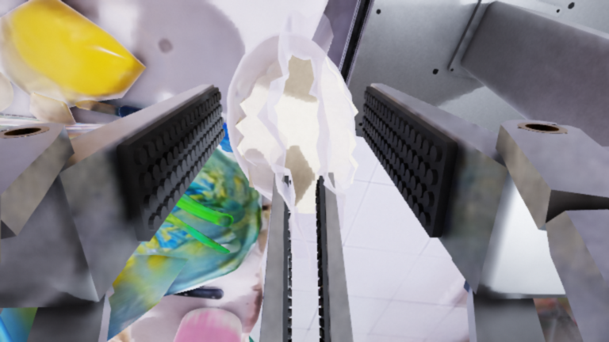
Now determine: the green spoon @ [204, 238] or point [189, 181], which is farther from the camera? The green spoon @ [204, 238] sits farther back.
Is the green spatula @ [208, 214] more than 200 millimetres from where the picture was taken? Yes
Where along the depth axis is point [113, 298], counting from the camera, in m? 0.474 metres, roughly.
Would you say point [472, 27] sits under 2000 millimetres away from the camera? Yes
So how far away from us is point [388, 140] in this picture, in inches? Depth: 3.8 inches.
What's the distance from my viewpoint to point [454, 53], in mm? About 730 millimetres from the camera.
